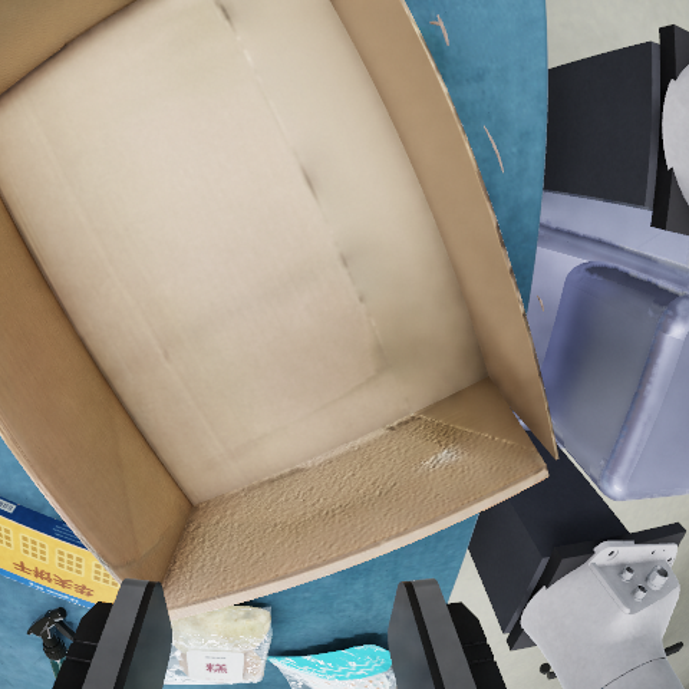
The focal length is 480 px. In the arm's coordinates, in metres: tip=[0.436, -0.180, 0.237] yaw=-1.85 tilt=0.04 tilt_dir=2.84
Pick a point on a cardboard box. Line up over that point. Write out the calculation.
Cardboard box: at (261, 191)
Going straight down, the gripper lands at: (282, 295)
Error right in the picture ≈ -0.013 m
Error up in the picture ≈ 0.069 m
Picture right, in the arm's axes = (cos(yaw), sin(yaw)) = (cos(-1.85), sin(-1.85)) = (-0.276, -0.961)
Picture up, in the arm's axes = (-sin(yaw), cos(yaw)) = (0.961, -0.276)
Move = error right × picture right + error up × picture up = -0.013 × (-0.276, -0.961) + 0.069 × (0.961, -0.276) = (0.070, -0.007) m
New position = tip + move = (0.436, -0.180) + (0.070, -0.007) = (0.506, -0.187) m
Distance to move = √(0.070² + (-0.007)²) = 0.070 m
Lined up before moving (within 0.02 m)? 0.070 ≥ 0.02, so no
